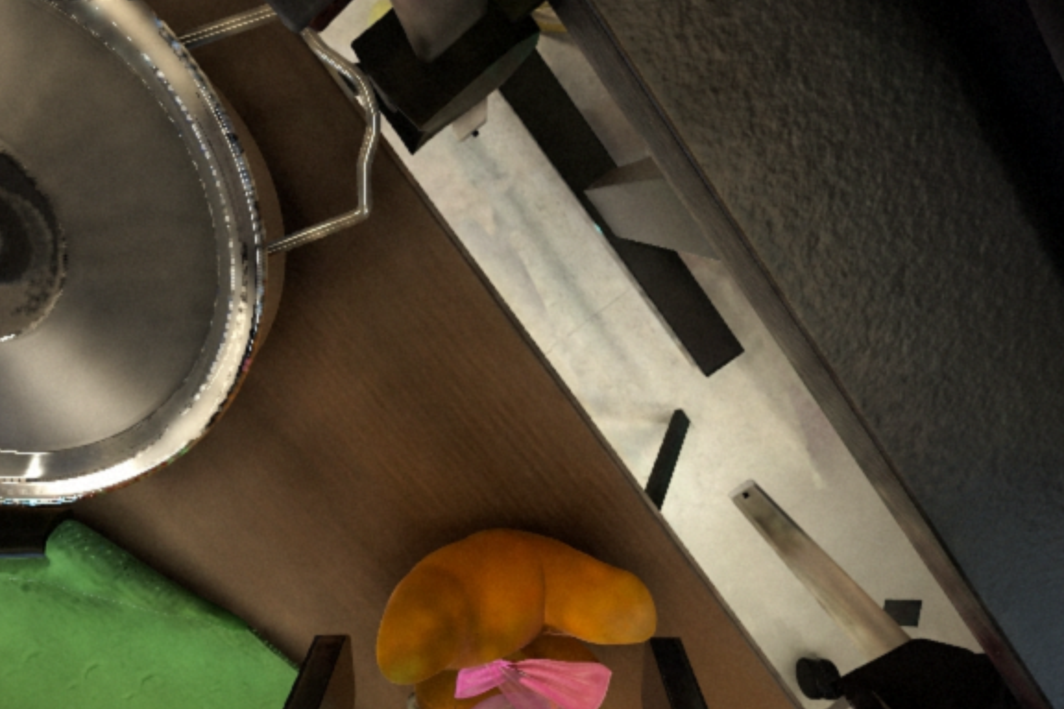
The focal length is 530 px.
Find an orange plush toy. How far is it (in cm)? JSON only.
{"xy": [519, 669], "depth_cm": 12.0}
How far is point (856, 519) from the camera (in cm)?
95.8
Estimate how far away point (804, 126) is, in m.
0.080
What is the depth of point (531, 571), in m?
0.121
